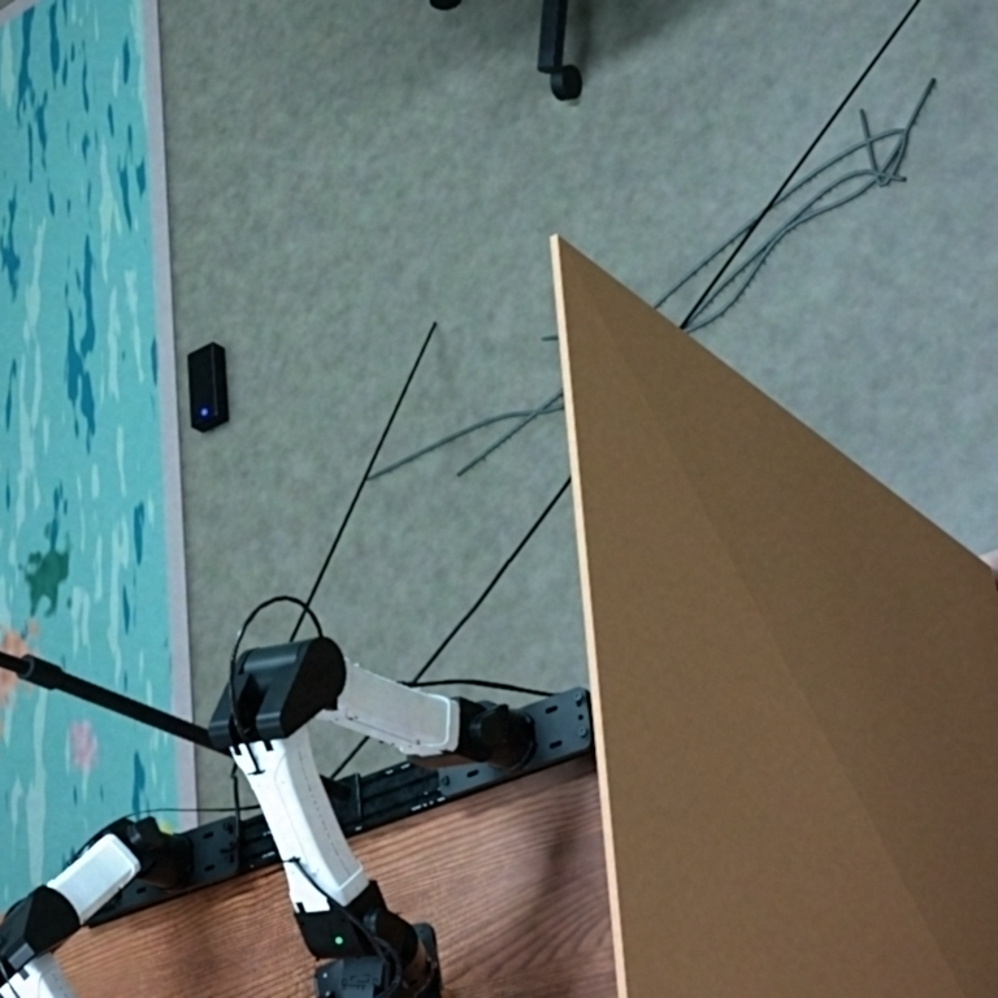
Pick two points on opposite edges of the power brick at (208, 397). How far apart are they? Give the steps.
Real size ≈ 15.5 cm
Edges: (205, 344), (210, 429)
Size in pixels = sqrt((210 - 205)^2 + (429 - 344)^2) = 85 px
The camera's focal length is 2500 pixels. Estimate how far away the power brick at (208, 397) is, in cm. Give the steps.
Depth = focal length * real size / size in pixels = 2500 * 15.5 / 85 = 455.9 cm
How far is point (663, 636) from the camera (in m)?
1.779
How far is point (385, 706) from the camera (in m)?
2.494
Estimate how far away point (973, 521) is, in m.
3.301
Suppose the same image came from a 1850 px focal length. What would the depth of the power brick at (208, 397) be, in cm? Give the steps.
Depth = focal length * real size / size in pixels = 1850 * 15.5 / 85 = 337.4 cm
